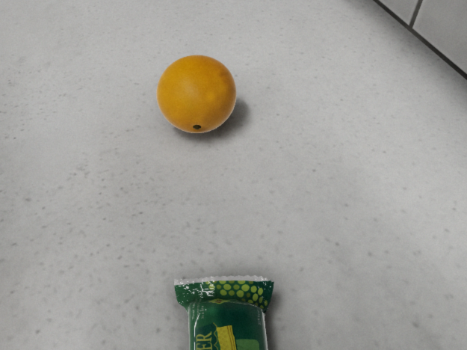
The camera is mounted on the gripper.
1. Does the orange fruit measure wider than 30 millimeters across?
Yes.
